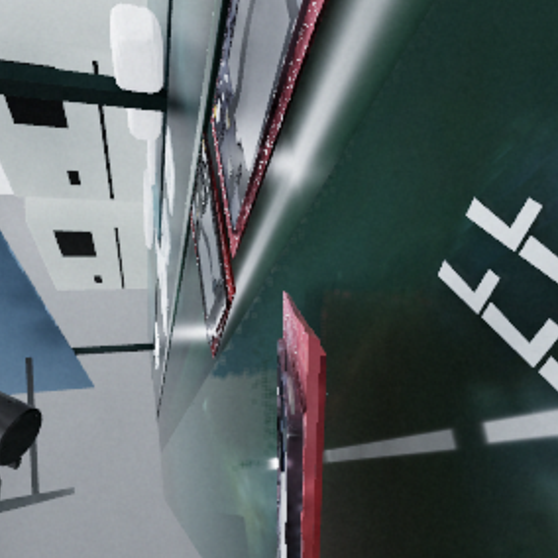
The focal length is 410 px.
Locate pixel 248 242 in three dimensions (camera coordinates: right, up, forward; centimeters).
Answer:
(-3.4, 1.7, 45.2)

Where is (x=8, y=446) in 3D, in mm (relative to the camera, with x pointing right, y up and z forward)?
(-243, -160, 330)

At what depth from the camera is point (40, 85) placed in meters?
0.982

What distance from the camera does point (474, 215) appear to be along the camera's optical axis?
15.0 cm

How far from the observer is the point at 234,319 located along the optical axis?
0.517m

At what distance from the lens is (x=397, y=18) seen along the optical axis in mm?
219

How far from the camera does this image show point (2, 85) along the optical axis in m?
0.967

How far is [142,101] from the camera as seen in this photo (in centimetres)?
105.8

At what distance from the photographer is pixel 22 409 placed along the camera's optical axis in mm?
344

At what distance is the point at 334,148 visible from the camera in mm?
272

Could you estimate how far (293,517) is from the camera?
104 millimetres
